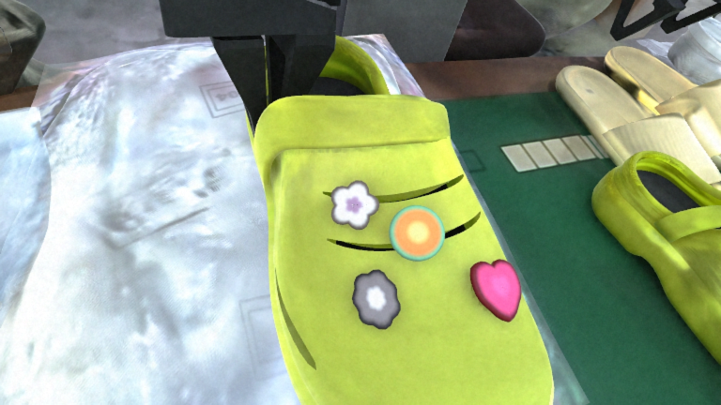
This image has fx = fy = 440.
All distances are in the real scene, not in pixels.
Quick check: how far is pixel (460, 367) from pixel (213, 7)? 16.7 cm
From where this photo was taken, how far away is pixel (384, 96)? 17.9 cm
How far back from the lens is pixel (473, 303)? 17.4 cm
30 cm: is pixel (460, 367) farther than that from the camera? no
